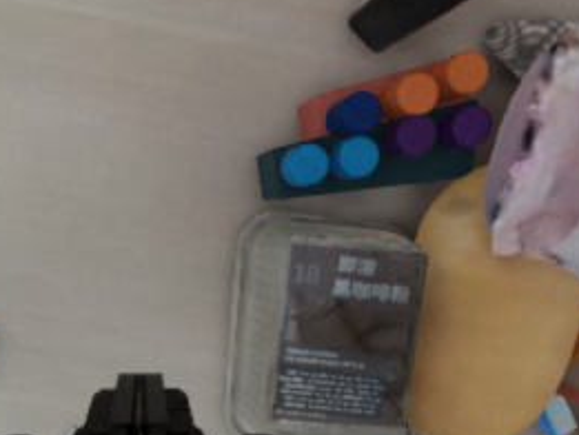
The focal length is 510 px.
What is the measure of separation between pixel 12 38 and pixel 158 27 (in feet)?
0.330

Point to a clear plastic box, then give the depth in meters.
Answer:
(316, 294), 0.334 meters

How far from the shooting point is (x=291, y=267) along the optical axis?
32.9 centimetres

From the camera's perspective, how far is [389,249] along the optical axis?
0.347m

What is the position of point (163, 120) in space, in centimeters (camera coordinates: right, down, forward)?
(-9.2, -6.7, 35.8)

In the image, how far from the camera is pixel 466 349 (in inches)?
13.44

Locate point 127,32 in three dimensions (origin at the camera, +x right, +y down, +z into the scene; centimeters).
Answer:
(-11.4, -12.6, 34.9)

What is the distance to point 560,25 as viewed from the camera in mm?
417

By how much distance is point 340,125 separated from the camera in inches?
13.17

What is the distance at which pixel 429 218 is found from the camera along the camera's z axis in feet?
1.204

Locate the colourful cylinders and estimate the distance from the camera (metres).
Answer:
(389, 112), 0.354 metres

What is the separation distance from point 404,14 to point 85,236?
0.793 feet

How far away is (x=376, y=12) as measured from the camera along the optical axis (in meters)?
0.359

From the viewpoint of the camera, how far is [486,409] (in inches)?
13.58

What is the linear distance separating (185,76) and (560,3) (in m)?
0.265
